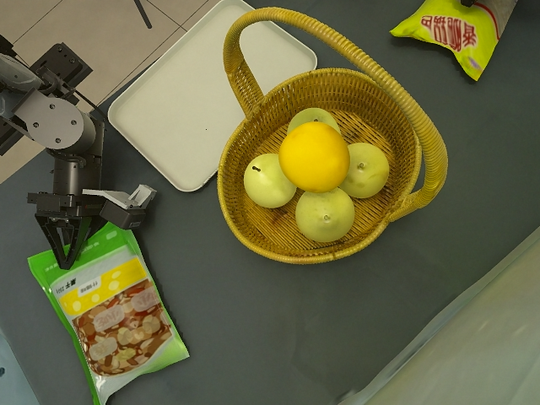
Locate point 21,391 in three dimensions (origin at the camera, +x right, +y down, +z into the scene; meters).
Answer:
(-0.358, 0.273, 0.490)

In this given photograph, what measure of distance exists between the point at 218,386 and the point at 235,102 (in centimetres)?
41.3

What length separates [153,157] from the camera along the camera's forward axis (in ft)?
1.762

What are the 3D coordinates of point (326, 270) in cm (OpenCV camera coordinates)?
(7.7, 9.3, 46.5)

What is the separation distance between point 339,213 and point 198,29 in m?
0.416

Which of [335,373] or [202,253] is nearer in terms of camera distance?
[335,373]

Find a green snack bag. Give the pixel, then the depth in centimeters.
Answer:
(105, 284), 44.6 centimeters

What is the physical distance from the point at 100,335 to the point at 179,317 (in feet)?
0.322

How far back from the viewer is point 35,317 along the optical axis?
19.69 inches

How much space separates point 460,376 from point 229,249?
1.022 feet

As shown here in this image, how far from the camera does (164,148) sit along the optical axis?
0.539m

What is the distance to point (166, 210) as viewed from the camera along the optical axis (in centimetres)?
51.6

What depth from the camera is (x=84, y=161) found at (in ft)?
1.435

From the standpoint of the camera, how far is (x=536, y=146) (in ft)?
1.545

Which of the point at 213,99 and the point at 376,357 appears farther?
the point at 213,99

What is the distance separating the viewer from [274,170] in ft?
1.370

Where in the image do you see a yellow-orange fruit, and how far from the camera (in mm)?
(310, 155), 369 mm

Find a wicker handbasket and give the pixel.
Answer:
(397,198)

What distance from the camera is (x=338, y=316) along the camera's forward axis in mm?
448
